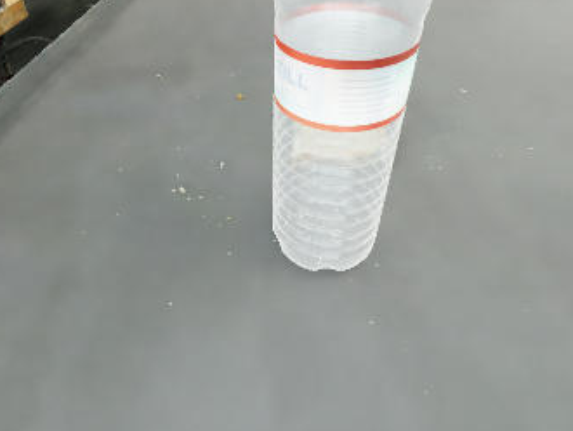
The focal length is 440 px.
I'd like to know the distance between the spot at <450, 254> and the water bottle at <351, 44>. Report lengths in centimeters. 16.0 cm
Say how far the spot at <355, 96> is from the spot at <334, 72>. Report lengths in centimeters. 1.3 cm
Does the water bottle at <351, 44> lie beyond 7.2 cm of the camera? yes
